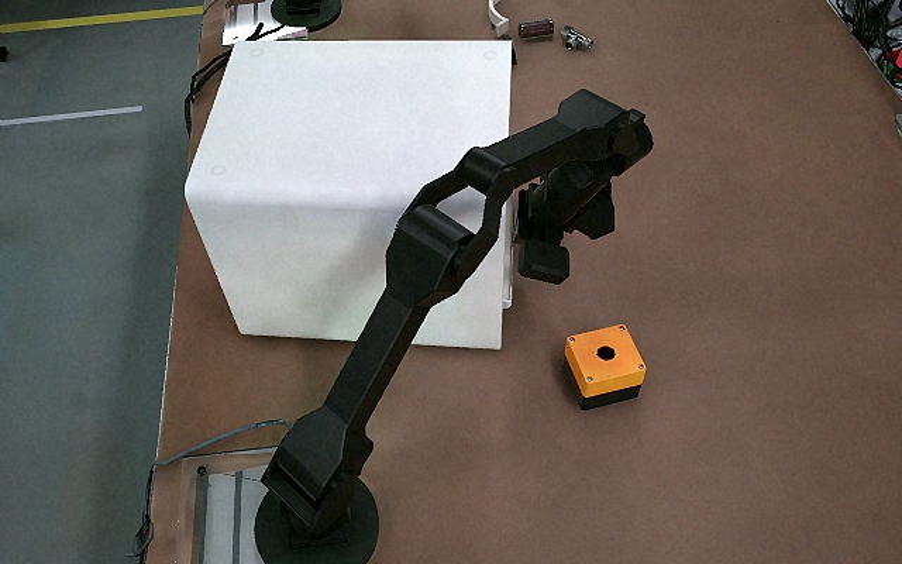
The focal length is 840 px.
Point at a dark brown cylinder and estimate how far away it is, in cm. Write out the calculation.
Position in the image: (530, 30)
Edge pixels: (518, 31), (553, 26)
Apparent size = √((553 - 518)² + (31 - 26)²) = 35 px
Real size ≈ 6.6 cm
Depth = focal length · real size / apparent size = 840 · 6.6 / 35 = 158.4 cm
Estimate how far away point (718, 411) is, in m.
1.045
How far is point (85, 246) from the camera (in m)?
2.259
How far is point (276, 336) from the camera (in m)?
1.132
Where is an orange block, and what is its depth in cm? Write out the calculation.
Position in the image: (592, 368)
Edge pixels: (566, 376), (641, 357)
Apparent size = √((641 - 566)² + (376 - 357)²) = 77 px
Real size ≈ 9.9 cm
Depth = focal length · real size / apparent size = 840 · 9.9 / 77 = 108.0 cm
